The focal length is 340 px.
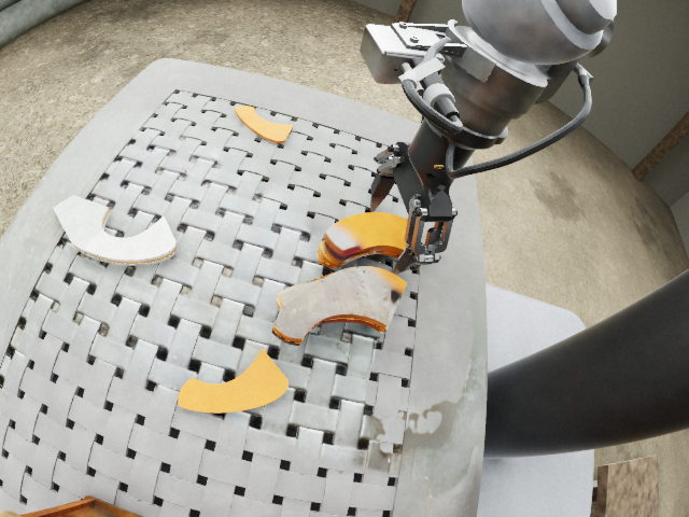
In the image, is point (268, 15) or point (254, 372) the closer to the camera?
point (254, 372)

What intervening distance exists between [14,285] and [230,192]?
0.943 ft

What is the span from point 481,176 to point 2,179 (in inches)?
64.92

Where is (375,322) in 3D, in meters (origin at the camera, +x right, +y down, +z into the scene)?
(0.028, 0.058, 0.301)

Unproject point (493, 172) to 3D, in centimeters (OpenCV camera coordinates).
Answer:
(57.7, -33.1, 120.0)

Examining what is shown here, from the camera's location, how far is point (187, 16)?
1.324 metres

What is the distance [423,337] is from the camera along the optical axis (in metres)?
0.350

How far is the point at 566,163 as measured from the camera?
1.491 meters

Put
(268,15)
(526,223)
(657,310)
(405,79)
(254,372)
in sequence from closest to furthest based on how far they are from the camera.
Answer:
(405,79) < (657,310) < (254,372) < (526,223) < (268,15)

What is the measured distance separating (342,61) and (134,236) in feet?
4.476

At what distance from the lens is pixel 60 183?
31.9 cm

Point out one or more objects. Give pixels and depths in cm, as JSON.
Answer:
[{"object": "stacked scale", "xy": [368, 289], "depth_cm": 31.1}]

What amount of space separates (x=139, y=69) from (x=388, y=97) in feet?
3.340

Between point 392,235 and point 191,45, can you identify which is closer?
point 392,235

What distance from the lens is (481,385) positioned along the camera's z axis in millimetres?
337

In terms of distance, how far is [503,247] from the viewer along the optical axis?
1.002 m

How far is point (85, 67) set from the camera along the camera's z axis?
968 mm

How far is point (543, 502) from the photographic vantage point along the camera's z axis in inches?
14.80
